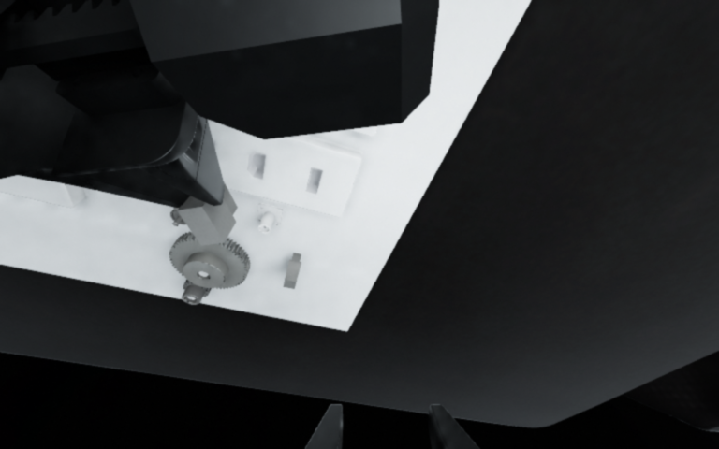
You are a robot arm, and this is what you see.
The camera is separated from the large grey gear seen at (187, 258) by 249 millimetres.
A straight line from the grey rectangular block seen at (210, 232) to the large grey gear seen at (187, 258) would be 133 millimetres long.
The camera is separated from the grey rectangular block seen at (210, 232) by 139 millimetres.
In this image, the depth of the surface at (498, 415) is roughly 508 millimetres.
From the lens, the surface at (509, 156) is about 199 millimetres away.
